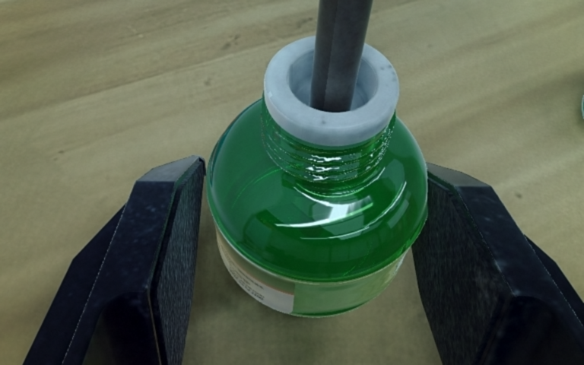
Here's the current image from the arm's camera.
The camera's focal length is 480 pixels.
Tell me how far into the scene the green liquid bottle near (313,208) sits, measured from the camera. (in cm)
8.1
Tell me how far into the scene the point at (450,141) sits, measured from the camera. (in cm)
14.4
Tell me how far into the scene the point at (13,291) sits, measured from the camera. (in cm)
10.9
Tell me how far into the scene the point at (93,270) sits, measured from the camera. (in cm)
7.1
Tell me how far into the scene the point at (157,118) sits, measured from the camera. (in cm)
14.2
